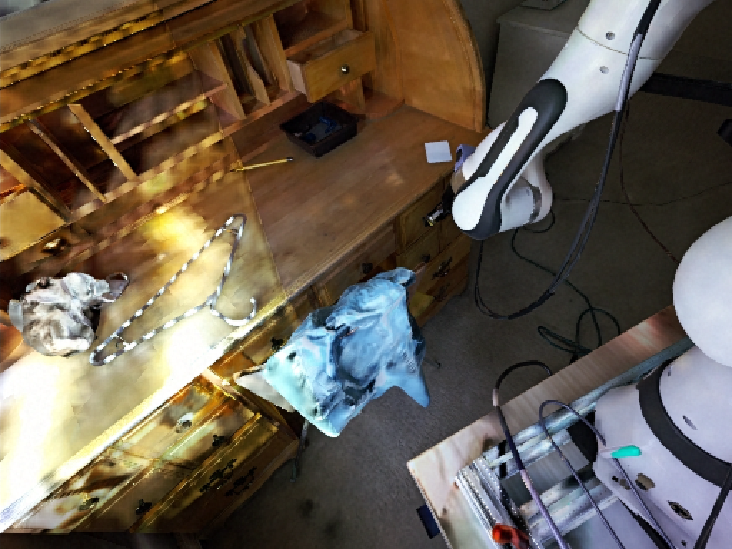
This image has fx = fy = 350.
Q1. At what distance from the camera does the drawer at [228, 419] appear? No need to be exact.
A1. 82 cm

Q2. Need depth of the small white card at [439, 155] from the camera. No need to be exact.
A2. 90 cm

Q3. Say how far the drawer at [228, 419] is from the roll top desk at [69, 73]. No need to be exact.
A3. 72 cm

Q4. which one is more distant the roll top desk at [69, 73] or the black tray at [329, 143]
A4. The black tray

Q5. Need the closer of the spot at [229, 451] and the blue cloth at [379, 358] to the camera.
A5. The blue cloth at [379, 358]

